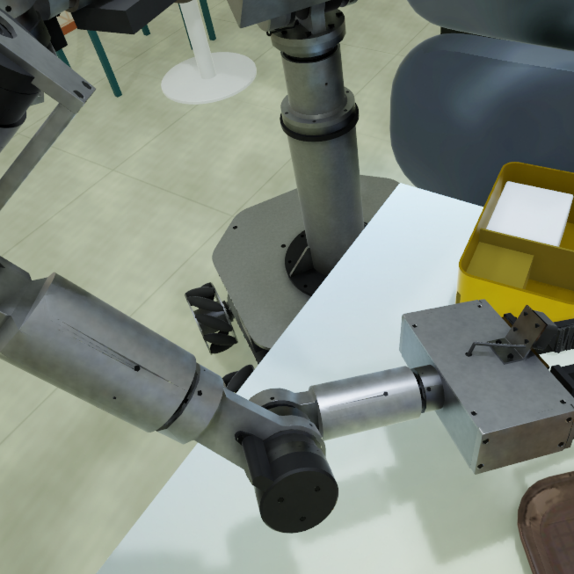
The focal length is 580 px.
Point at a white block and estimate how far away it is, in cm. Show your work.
Position in the image: (528, 220)
Edges: (496, 204), (566, 221)
Size in the image = sqrt((566 - 496)^2 + (221 - 204)^2) = 72 px
True size ≈ 8.5 cm
Distance from the camera = focal length * true size / size in the image = 580 * 8.5 / 72 = 68.5 cm
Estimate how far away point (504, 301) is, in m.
0.622
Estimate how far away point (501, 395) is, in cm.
42.8
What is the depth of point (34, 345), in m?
0.296
